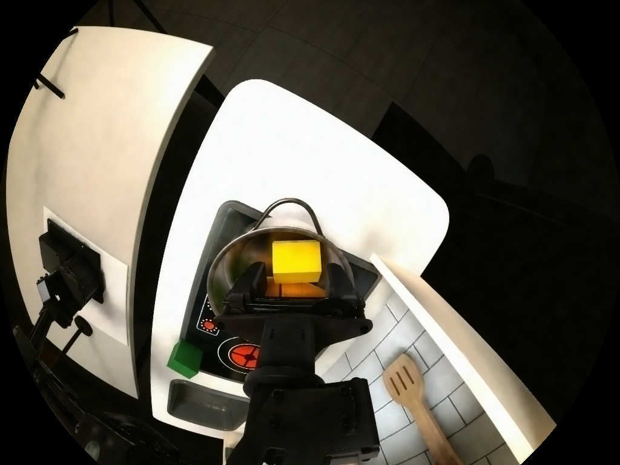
Tell me the distance from the viewpoint to the yellow block at (306, 264). Answer in cm. Roughly is fine. Leave out the unit. 18
Tell me the distance from the viewpoint to the wooden slotted spatula at (405, 389). Answer in cm. Roughly is fine. Leave out the unit. 15
Tell me the distance from the viewpoint to the green block at (186, 366). Answer in cm. Roughly is fine. Leave out the unit. 20
Tell me the distance from the viewpoint to the point at (359, 275). Answer in cm. Roughly is fine. Leave out the unit. 24
Tell me the distance from the viewpoint to the point at (100, 280). Answer in cm. Roughly is fine. Leave out the unit. 29
Tell me the distance from the viewpoint to the point at (450, 324). Answer in cm. Roughly is fine. Leave out the unit. 13
in the picture how much farther away the point at (497, 323) is than the point at (310, 323)
Answer in cm. Roughly is fine. Leave out the unit. 44
From the camera's point of view, is the point at (484, 399) or the point at (386, 385) farther away? point at (386, 385)
